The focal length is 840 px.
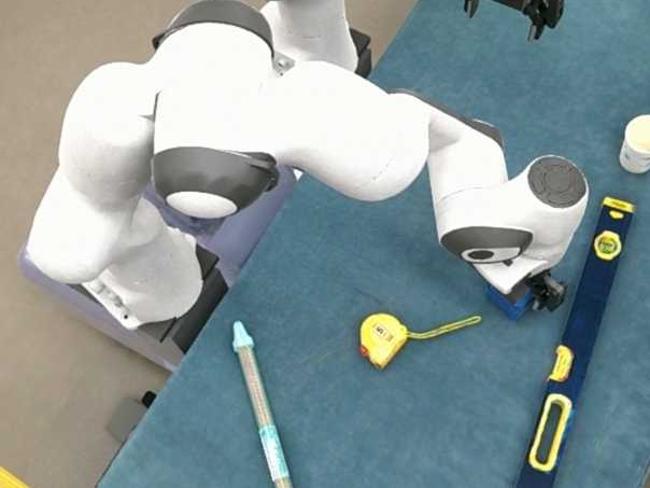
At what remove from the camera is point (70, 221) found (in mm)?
1012

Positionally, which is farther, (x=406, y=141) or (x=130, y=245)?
(x=130, y=245)

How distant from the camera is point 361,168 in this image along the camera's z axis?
32.42 inches

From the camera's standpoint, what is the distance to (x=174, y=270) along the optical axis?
4.210ft

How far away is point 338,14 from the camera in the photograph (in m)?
1.381

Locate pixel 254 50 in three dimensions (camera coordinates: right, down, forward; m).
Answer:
(-0.067, -0.185, 0.805)

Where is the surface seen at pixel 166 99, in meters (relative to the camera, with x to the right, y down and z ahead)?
(-0.149, -0.135, 0.788)

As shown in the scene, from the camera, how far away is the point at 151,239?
1.163 metres

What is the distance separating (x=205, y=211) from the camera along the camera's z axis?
0.788 metres

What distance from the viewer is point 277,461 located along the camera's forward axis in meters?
1.239

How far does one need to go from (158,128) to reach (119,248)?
0.324 m

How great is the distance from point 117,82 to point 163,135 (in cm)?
8.3

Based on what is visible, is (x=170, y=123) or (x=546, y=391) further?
(x=546, y=391)

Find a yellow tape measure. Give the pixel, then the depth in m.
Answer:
[383,344], 1.294 m

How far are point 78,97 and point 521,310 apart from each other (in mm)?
762

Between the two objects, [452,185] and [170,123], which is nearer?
[170,123]

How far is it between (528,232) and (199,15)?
1.544 feet

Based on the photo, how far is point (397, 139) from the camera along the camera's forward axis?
83.4cm
